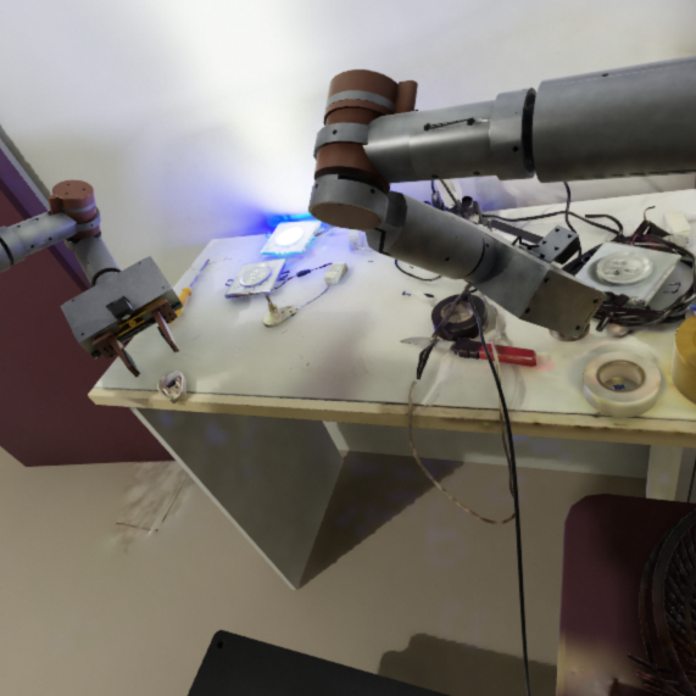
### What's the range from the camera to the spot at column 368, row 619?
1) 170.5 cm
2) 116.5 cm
2

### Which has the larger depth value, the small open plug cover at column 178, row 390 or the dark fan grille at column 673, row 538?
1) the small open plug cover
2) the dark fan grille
1

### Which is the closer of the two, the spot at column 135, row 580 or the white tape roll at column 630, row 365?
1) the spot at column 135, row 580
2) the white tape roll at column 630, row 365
2

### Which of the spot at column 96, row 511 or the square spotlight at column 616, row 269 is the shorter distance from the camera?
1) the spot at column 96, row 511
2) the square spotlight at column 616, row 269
2

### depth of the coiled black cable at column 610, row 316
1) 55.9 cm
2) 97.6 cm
1

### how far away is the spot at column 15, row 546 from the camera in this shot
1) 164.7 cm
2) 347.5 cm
1

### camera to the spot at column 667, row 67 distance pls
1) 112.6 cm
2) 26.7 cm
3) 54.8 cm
2

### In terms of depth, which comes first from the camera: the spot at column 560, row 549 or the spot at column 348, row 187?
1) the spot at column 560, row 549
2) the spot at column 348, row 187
2

